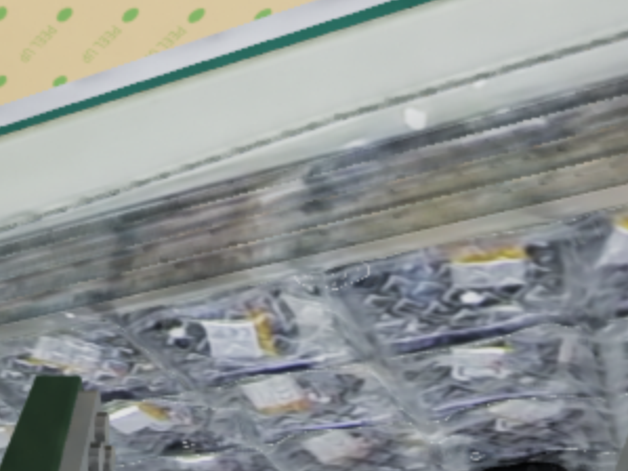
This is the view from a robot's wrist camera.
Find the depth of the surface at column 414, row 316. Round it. ~27 centimeters.
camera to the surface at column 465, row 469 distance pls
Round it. ~38 centimeters.
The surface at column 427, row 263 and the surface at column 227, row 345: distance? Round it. ~8 centimeters.
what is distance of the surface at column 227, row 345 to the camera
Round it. ~29 centimeters.
